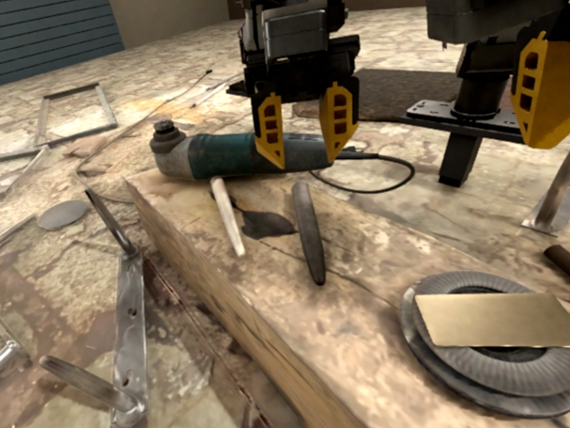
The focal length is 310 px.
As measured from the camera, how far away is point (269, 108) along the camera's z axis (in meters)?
0.29

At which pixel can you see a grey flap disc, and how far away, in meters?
(563,374), 0.208 meters

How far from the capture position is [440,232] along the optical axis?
57.2cm

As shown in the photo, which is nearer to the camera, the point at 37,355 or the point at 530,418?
the point at 530,418

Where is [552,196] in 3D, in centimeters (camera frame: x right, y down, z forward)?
(36.9, -2.3, 53.2)

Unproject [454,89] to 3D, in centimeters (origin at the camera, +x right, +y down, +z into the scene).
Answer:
(47.2, -36.5, 105.5)

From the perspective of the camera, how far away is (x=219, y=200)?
1.289ft

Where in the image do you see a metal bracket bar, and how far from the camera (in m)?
[130, 291], 0.476 m

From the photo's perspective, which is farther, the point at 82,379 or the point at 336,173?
the point at 336,173

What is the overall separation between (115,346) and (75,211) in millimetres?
433

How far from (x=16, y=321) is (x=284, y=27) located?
1.894 ft

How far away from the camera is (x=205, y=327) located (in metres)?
0.42

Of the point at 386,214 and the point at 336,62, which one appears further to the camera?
the point at 386,214

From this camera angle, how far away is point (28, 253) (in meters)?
0.57

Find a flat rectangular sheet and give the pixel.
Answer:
(479,326)

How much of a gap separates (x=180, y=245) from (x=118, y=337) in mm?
168

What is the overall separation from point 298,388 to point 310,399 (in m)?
0.02

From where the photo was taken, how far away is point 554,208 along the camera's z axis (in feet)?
1.77

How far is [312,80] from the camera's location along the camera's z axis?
31.3 centimetres

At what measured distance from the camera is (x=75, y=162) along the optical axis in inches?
35.74
